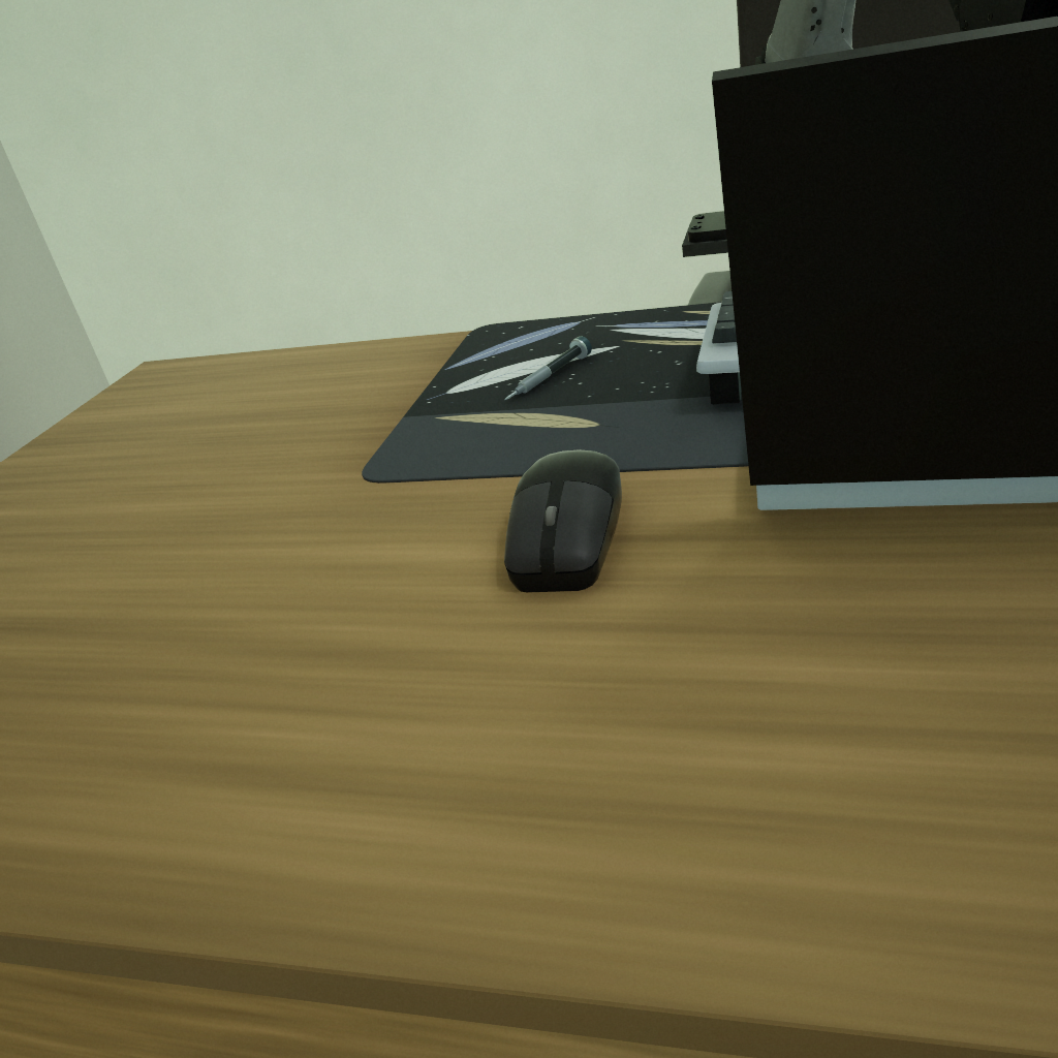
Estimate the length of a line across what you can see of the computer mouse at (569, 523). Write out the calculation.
Actual size ≈ 6.0 cm
Opposite edges: (509, 513), (614, 531)
Size in pixels = √((614 − 509)² + (531 − 513)²) = 107 px
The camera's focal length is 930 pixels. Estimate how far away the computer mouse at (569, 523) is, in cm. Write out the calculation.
Distance from the camera = focal length × actual size / size in pixels = 930 × 6.0 / 107 = 52.1 cm
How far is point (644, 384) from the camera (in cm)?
70.1
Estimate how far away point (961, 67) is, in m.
0.324
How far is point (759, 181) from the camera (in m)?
0.369
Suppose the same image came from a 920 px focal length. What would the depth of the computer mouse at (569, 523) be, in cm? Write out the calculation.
Distance from the camera = focal length × actual size / size in pixels = 920 × 6.0 / 107 = 51.6 cm
